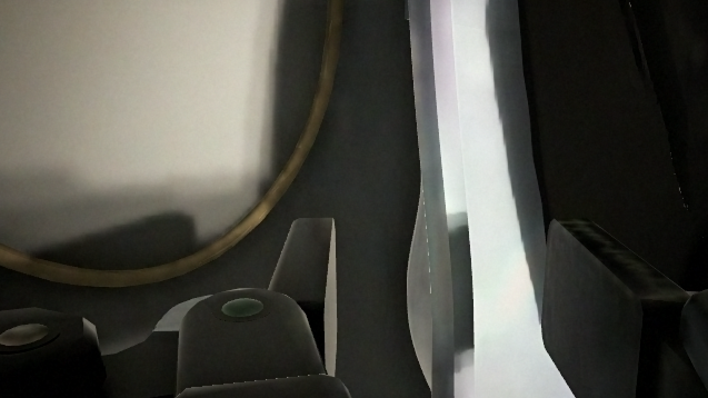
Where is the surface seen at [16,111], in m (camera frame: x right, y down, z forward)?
(-0.056, -0.014, 0.114)

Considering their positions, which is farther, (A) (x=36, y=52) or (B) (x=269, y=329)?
(A) (x=36, y=52)

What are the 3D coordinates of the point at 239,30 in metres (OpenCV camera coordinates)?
(-0.022, -0.032, 0.131)

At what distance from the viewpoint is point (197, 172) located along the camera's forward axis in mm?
132

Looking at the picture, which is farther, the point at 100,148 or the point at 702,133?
the point at 702,133

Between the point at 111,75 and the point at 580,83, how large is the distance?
10.4cm

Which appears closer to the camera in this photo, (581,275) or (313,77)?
(581,275)

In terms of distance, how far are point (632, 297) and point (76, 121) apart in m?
0.093

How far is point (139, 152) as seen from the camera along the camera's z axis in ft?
0.414

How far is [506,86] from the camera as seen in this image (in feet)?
0.534

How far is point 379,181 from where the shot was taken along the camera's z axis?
6.08 inches

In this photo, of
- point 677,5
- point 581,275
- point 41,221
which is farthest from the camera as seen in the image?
point 677,5

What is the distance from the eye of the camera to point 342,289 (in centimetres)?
15.5

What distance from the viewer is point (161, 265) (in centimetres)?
13.0

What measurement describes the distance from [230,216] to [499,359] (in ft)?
0.278

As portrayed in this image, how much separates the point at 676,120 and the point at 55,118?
0.148 m

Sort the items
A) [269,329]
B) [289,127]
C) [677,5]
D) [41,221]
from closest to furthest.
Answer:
[269,329], [41,221], [289,127], [677,5]

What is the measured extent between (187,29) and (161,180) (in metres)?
0.028

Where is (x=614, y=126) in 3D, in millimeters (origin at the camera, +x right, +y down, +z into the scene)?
(65, -18, 172)

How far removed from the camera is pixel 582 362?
94 mm

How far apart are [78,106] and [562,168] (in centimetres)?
10.8

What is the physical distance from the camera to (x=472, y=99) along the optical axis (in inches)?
6.24

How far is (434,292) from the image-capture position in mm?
115
